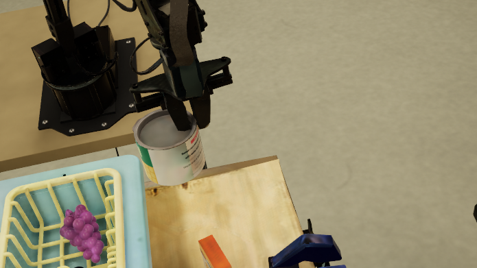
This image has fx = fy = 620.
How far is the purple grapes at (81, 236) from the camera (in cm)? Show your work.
True size ≈ 3.5 cm
Edge pixels: (72, 246), (96, 222)
Size in pixels = √((96 − 72)² + (246 − 222)²) = 34 px
Distance from the camera = focal length × true size ÷ size in pixels = 620 × 3.5 ÷ 34 = 63.8 cm
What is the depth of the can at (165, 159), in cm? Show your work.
True size ≈ 6.4 cm
Edge pixels: (143, 166), (203, 150)
Size in pixels = √((203 − 143)² + (166 − 150)²) = 62 px
Distance from the camera = focal length × true size ÷ size in pixels = 620 × 6.4 ÷ 62 = 64.0 cm
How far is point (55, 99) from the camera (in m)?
1.000
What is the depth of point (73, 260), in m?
0.689
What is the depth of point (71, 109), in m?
0.941
